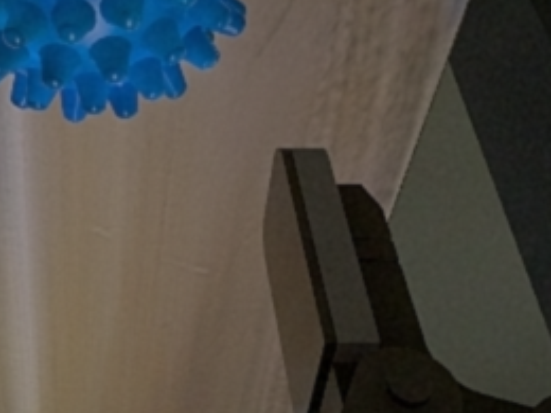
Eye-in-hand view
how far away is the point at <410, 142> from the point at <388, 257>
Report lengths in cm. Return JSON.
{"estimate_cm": 15.5}
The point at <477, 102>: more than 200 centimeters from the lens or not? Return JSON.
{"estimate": false}
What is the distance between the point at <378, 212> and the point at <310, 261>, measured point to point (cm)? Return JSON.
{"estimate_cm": 1.8}
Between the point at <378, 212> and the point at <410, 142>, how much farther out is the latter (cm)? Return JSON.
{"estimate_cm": 14.6}
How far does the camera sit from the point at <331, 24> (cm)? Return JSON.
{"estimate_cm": 25.4}
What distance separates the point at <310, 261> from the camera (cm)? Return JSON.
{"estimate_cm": 13.1}
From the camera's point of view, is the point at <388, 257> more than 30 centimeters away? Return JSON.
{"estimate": false}
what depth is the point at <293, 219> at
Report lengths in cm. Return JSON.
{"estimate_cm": 13.9}
